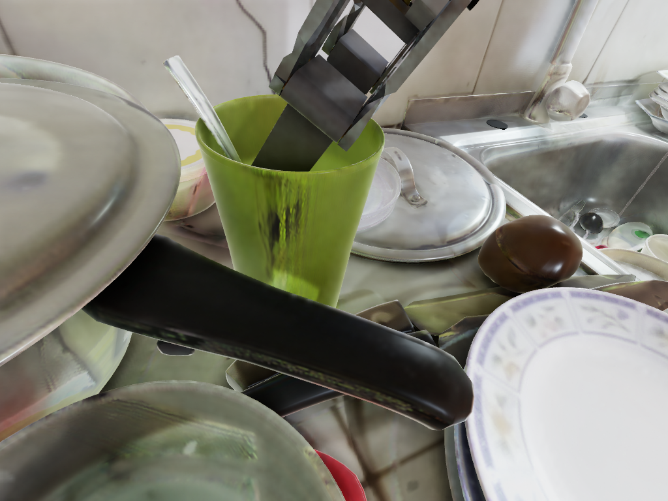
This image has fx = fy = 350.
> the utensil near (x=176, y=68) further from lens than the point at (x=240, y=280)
Yes
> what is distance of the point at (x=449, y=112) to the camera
Roughly 20.2 inches
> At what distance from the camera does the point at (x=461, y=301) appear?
Roughly 10.5 inches
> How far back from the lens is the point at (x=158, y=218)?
Roughly 4.8 inches
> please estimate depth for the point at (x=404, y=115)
Roughly 19.0 inches
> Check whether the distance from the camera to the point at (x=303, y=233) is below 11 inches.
Yes
